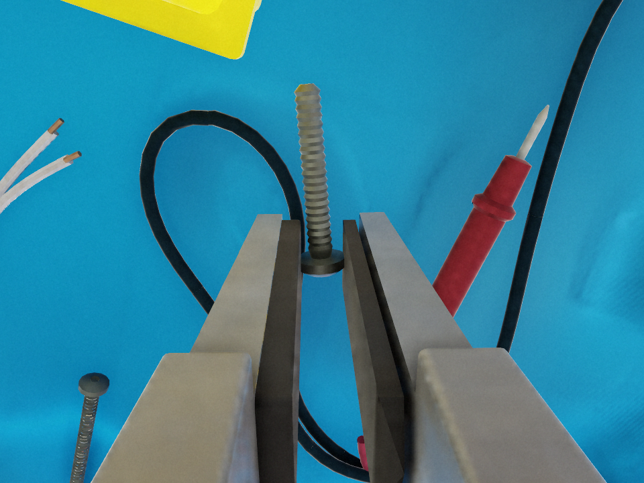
Between the long metal screw at x=88, y=389 and the red test probe at x=472, y=249, the end-of-arm tool is nearest to the red test probe.
